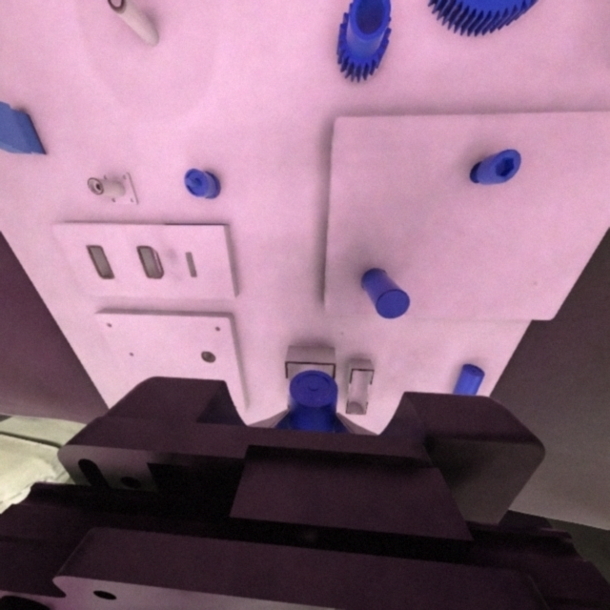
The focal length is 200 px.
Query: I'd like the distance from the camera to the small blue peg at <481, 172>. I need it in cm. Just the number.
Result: 9.3
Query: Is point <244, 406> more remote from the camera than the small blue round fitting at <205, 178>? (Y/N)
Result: Y
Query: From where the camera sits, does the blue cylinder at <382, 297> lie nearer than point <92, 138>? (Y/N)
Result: Y
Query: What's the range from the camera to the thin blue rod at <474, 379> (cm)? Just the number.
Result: 15.8
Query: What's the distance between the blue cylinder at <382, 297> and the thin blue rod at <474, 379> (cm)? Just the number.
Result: 13.0
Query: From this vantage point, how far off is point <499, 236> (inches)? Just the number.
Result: 4.5
